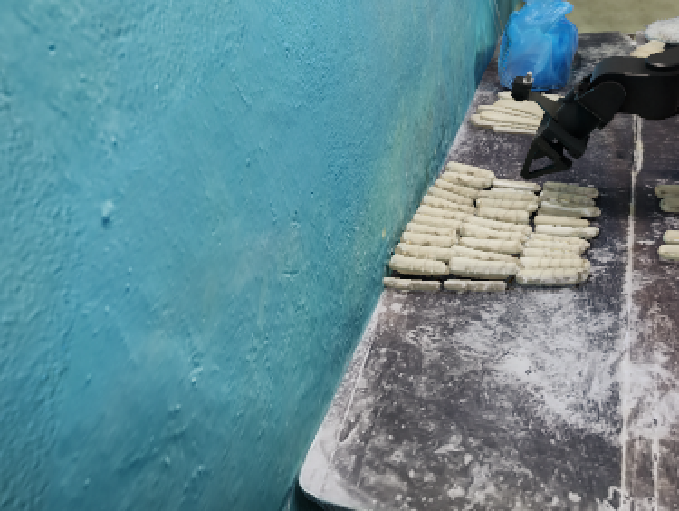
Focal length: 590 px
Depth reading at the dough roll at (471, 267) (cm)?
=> 84.0 cm
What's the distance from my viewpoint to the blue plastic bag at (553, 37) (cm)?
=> 123.0 cm
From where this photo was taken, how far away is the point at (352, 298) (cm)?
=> 78.7 cm
